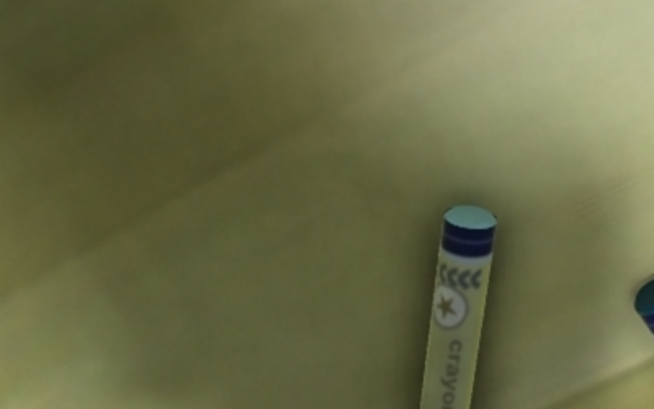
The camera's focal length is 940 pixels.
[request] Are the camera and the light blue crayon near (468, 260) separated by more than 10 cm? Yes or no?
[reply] Yes
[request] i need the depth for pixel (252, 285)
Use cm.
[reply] 19.5 cm
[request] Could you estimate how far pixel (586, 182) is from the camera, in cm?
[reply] 18.0 cm
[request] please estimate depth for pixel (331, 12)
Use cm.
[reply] 17.2 cm
